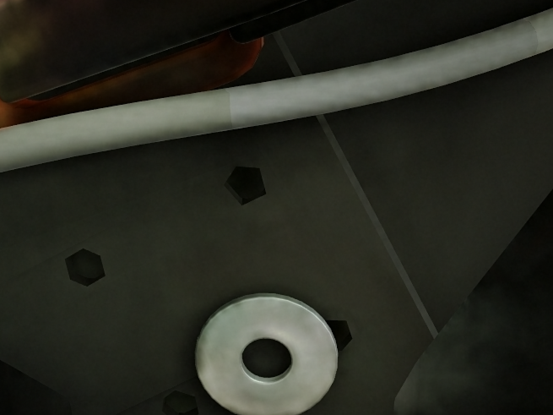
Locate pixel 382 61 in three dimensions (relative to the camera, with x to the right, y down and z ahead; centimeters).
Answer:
(1.2, -1.6, 8.1)

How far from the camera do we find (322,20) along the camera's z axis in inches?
3.99

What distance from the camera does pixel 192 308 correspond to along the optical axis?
4.04 inches

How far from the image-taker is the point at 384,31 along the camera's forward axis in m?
0.10

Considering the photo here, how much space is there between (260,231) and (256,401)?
2.5 centimetres

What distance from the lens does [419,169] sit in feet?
0.35

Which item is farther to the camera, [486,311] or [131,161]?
[131,161]

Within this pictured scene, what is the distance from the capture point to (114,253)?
0.10m

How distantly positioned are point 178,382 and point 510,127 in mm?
61

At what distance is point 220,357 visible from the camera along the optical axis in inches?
4.03

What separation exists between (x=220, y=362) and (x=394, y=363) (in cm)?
2.5

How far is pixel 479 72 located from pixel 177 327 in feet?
0.18

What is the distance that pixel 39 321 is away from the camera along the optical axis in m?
0.10

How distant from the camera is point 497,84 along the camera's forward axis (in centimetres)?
10.3

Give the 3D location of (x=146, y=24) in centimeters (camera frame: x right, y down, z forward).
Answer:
(-1.3, -1.9, 7.5)
